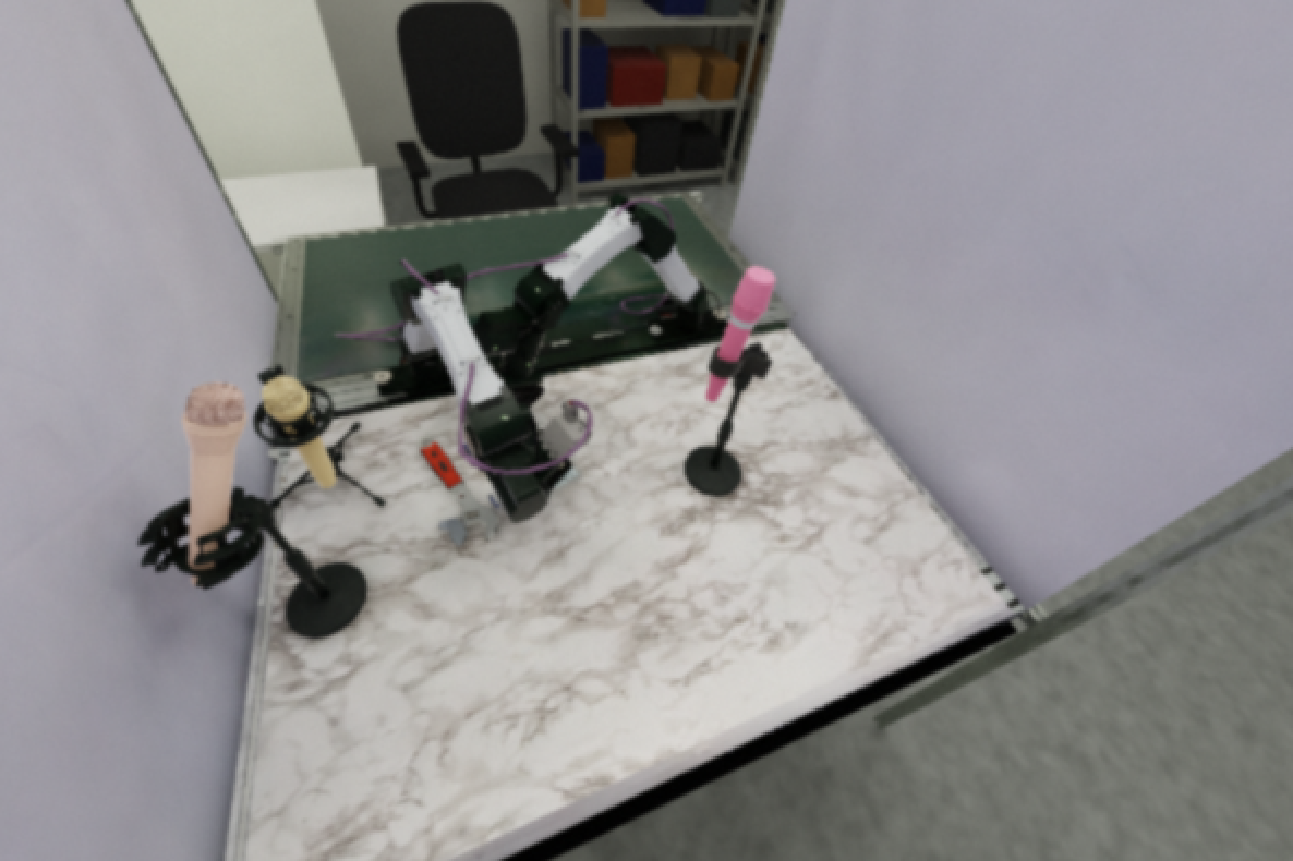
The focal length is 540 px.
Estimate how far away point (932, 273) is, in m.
0.986
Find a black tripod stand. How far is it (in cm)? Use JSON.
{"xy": [304, 426], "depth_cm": 73.2}
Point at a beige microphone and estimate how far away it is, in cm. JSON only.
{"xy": [216, 428], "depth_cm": 52.4}
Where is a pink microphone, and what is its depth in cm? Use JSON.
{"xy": [755, 277], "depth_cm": 70.0}
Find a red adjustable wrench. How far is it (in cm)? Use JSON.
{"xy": [487, 517], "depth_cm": 92.5}
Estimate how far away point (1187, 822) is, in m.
1.353
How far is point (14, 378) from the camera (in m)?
0.486
